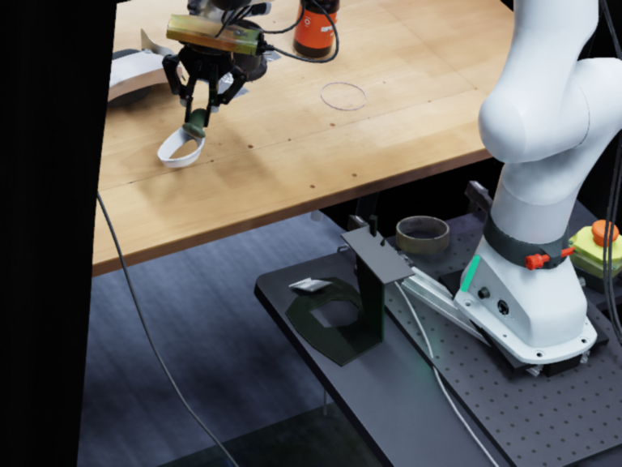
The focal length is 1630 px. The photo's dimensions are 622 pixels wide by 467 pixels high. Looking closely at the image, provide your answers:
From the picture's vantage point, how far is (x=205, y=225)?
248.0 cm

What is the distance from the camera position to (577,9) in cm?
211.5

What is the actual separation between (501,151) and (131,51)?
772 mm

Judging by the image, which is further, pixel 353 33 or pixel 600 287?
pixel 353 33

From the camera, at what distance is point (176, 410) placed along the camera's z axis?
3.352 m

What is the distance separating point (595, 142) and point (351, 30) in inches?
32.40

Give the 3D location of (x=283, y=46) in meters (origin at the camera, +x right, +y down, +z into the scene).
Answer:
(-0.048, -0.328, 2.873)

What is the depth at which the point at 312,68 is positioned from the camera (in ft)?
9.303

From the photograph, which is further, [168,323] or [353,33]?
[168,323]

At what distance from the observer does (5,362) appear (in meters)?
2.240

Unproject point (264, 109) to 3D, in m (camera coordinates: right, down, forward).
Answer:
(-0.078, -0.207, 2.726)

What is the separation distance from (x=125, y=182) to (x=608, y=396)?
0.802 m

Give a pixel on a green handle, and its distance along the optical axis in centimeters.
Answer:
(184, 134), 251.9 centimeters

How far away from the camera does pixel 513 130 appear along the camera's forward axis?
2.128 metres

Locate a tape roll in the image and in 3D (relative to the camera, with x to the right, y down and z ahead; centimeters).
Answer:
[419,248], at (16.6, 2.3, 249.2)

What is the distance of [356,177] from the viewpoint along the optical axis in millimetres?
2624

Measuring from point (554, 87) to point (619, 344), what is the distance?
1.567 feet

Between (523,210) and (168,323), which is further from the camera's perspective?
(168,323)

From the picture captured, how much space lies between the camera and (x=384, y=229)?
366.7cm
